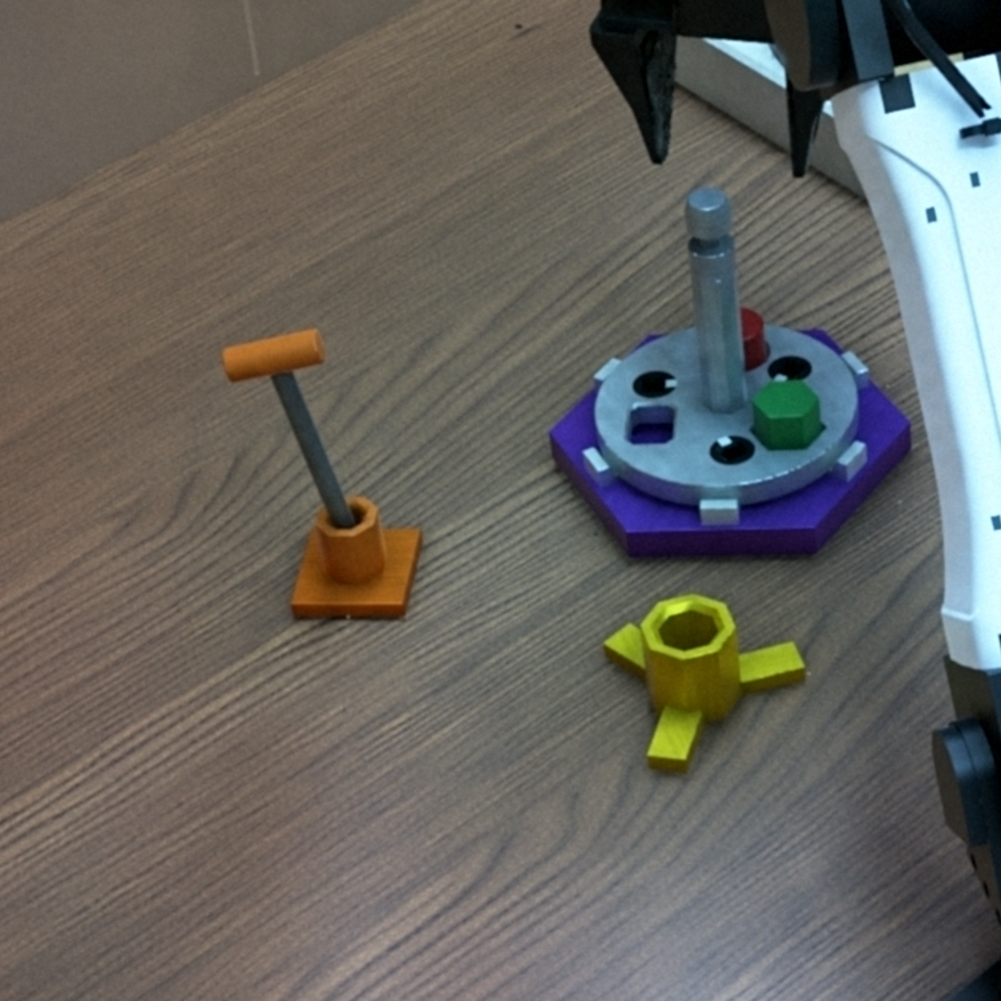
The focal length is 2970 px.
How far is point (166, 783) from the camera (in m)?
1.210
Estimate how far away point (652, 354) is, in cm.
134.3
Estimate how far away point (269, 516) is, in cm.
133.5
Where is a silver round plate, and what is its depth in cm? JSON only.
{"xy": [687, 390], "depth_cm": 132.0}
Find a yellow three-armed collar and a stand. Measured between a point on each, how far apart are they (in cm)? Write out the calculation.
Yellow three-armed collar: pixel (695, 626), depth ≈ 120.9 cm
Stand: pixel (382, 570), depth ≈ 128.2 cm
Offset in the image plane ≈ 13.4 cm
Depth offset = 128.2 - 120.9 = 7.3 cm
Straight-line distance = sqrt(offset in the image plane^2 + depth offset^2) = sqrt(13.4^2 + 7.3^2) = 15.3 cm
